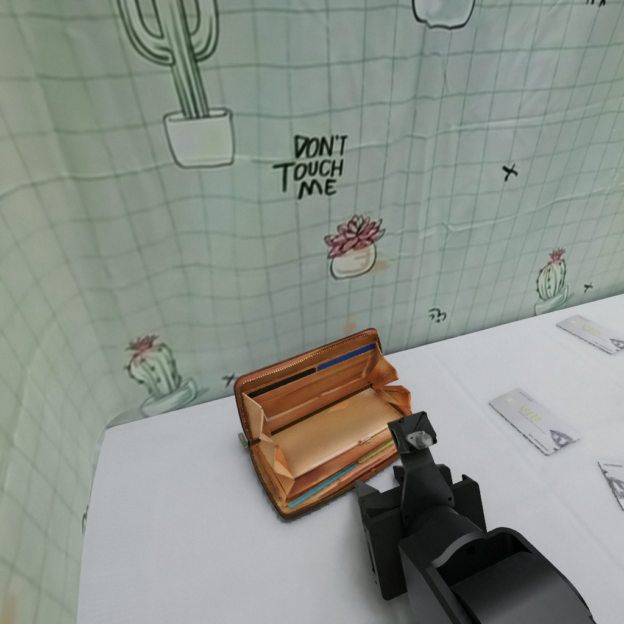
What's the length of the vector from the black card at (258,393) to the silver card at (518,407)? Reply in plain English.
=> The silver card at (518,407) lies at a distance from the black card at (258,393) of about 327 mm.
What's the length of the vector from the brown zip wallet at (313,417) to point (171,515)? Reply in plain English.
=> Point (171,515) lies at a distance from the brown zip wallet at (313,417) of about 185 mm.
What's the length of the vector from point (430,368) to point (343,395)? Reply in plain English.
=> Point (343,395) lies at a distance from point (430,368) of about 144 mm.
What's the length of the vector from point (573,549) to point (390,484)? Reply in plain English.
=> Point (390,484) lies at a distance from point (573,549) of about 165 mm.
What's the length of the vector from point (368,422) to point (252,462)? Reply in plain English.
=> Point (252,462) lies at a distance from point (368,422) of about 143 mm.
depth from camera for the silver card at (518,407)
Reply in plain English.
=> Looking through the camera, the silver card at (518,407) is about 452 mm away.
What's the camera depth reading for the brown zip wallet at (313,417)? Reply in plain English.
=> The distance from the camera to the brown zip wallet at (313,417) comes out to 447 mm.
